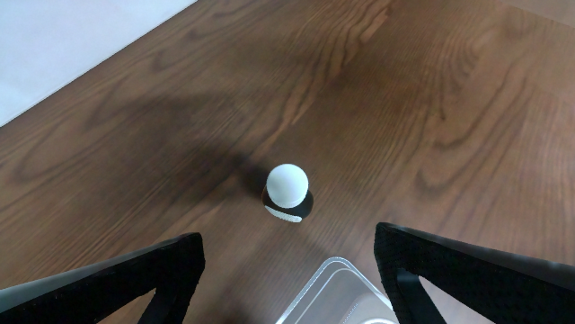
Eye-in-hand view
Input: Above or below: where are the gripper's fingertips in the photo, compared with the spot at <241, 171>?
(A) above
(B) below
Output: B
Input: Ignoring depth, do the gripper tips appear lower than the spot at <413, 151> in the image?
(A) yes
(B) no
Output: A
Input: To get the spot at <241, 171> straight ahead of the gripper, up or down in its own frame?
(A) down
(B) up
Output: A
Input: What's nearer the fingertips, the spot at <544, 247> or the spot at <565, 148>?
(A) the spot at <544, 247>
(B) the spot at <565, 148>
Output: A
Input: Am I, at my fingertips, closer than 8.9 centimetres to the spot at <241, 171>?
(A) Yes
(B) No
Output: B
